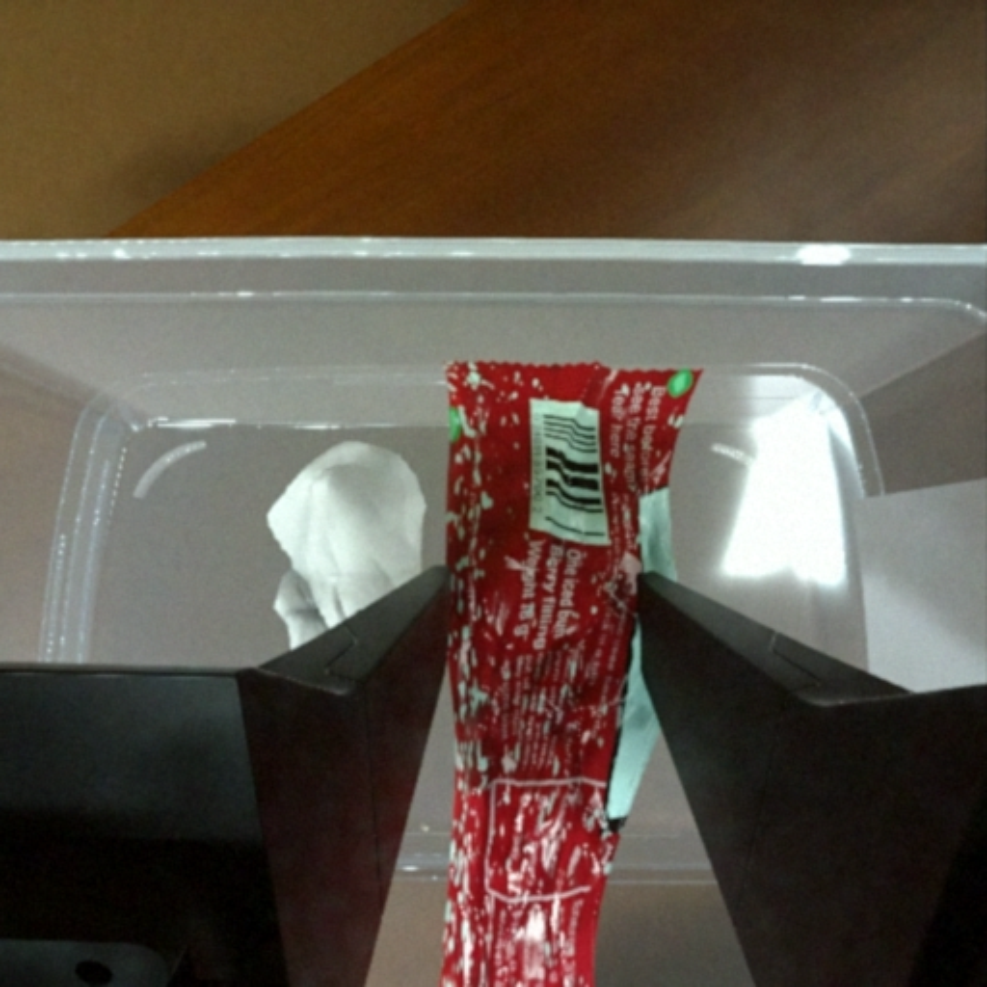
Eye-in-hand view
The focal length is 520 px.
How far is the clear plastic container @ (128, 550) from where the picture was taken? I'd say 21.2 cm.
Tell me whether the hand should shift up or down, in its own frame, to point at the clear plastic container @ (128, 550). Move the gripper down.
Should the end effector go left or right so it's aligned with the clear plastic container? Left, I think.
